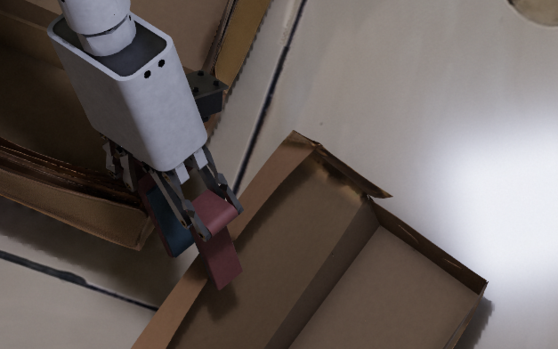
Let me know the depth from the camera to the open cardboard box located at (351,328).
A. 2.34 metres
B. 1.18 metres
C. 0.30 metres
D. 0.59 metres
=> A
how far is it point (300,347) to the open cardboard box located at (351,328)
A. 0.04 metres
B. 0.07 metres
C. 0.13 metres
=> A
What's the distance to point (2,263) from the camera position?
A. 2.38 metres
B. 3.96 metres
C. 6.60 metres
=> A
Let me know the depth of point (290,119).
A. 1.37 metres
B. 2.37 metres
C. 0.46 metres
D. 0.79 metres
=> B
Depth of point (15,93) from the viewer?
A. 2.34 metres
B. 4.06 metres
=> A
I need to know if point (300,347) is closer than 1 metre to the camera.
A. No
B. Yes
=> A
